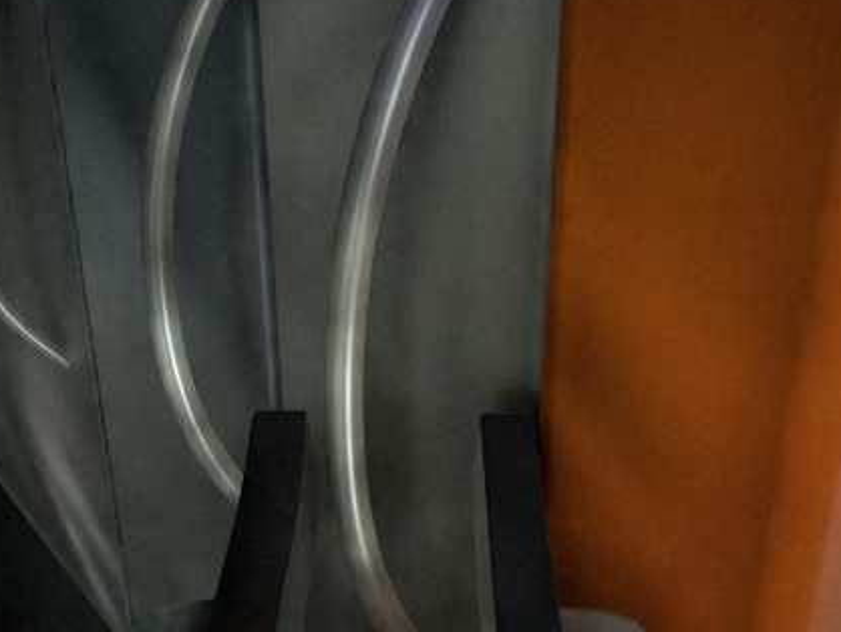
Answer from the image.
> The spot at (377,21): nearer than 6 inches to the end effector's fingertips? True or false?
true
> the spot at (508,365) or the spot at (656,73) closer to fingers
the spot at (508,365)
